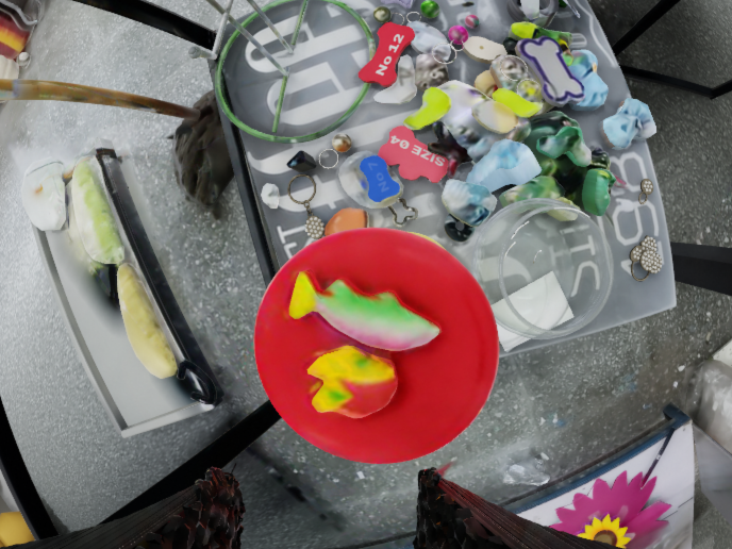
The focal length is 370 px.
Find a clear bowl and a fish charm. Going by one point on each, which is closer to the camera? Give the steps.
Clear bowl: pixel (542, 271), depth ≈ 24.4 cm
Fish charm: pixel (345, 389), depth ≈ 12.0 cm
Comparison: 12.0 < 24.4
Closer: fish charm
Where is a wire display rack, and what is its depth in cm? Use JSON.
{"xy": [349, 113], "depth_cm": 26.0}
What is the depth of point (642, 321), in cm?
54.9
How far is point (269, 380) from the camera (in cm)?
13.5
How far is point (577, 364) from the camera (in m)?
0.594
